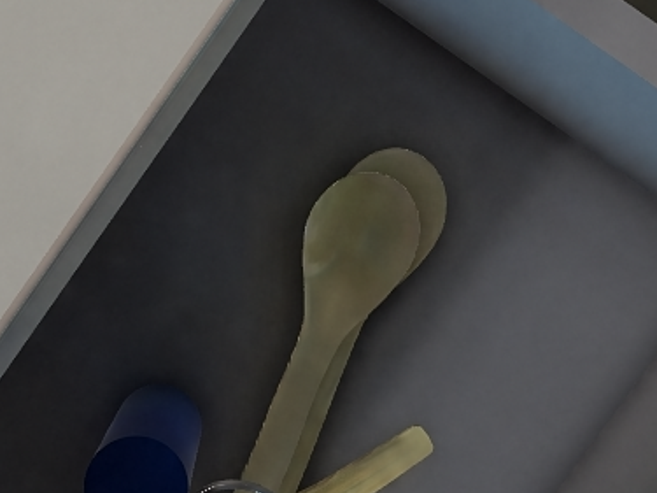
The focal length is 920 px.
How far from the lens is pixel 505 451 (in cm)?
32.9

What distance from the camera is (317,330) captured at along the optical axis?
30.2 cm

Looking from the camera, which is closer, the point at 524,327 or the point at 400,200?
the point at 400,200

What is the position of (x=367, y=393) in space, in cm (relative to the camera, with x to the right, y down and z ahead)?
(1.2, 5.0, 32.4)

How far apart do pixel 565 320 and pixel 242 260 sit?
0.367 feet

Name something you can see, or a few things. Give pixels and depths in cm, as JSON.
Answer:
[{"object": "blue cylinder", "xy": [144, 462], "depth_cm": 26.0}]

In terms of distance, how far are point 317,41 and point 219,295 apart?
9.3 cm

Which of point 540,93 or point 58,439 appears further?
point 58,439

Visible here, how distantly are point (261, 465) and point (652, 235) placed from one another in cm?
15.3

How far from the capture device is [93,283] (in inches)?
12.32

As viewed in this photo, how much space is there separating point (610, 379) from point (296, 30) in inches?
6.31

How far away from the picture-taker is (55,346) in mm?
314

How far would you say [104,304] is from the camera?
0.314 m

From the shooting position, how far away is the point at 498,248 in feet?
1.056

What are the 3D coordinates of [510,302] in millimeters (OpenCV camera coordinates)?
(61, 19, 324)

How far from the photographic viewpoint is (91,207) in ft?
0.470

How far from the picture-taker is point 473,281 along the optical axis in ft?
1.058
